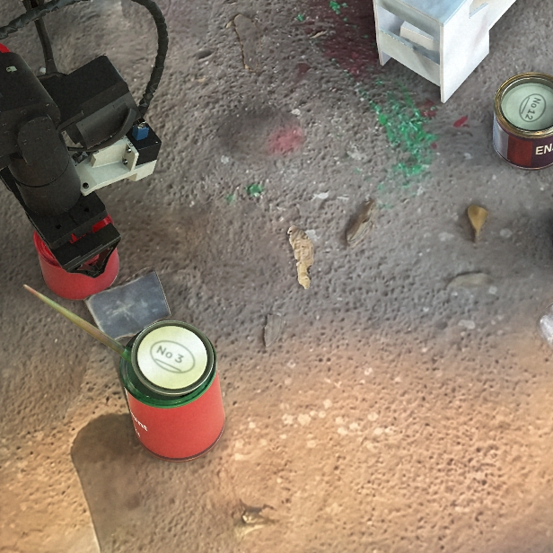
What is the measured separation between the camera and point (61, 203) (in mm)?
1771

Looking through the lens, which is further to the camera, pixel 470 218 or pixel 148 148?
pixel 470 218

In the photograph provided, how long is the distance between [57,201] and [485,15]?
1.684 feet

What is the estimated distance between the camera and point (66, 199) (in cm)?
177.2

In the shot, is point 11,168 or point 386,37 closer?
point 11,168

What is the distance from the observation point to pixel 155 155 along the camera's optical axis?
6.003 feet

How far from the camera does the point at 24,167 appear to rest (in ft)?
5.599

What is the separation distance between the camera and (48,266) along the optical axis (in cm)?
187.4

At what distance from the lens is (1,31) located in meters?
1.588

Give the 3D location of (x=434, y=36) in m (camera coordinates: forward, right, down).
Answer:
(1.910, 0.159, -0.243)

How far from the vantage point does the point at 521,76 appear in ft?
6.427

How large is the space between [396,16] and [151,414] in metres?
0.542

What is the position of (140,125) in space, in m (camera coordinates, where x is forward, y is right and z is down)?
(1.795, -0.129, -0.144)

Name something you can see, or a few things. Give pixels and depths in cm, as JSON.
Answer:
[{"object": "lid", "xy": [188, 356], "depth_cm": 172.9}, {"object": "paint can", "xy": [528, 98], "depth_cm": 194.8}]

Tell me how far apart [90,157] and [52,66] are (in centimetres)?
15.1

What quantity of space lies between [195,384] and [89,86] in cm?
28.6

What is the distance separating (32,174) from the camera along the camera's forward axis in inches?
67.61
